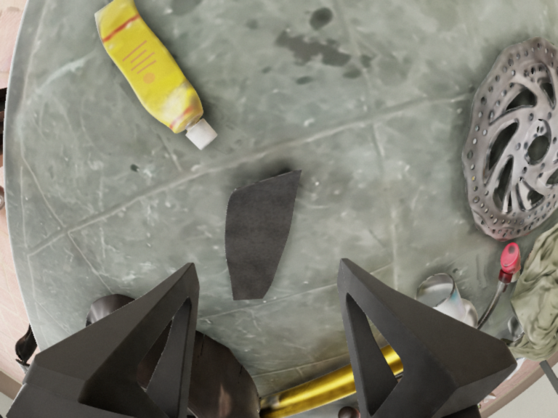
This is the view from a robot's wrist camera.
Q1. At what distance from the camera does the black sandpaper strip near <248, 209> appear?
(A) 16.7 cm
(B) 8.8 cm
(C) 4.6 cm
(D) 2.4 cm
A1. (A) 16.7 cm

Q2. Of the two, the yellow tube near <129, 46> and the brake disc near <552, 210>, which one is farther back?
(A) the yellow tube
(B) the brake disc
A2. (B) the brake disc

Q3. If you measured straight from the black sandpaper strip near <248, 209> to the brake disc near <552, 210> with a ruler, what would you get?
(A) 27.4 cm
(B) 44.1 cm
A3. (A) 27.4 cm

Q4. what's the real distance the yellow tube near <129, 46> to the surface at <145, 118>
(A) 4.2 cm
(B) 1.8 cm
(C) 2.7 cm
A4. (A) 4.2 cm

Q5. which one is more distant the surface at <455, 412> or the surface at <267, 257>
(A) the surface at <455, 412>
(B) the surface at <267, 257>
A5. (B) the surface at <267, 257>

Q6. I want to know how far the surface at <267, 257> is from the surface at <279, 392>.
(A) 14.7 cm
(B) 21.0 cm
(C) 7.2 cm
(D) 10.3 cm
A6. (B) 21.0 cm

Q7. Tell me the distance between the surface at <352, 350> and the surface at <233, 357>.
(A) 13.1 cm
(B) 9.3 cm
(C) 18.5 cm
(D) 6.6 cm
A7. (C) 18.5 cm

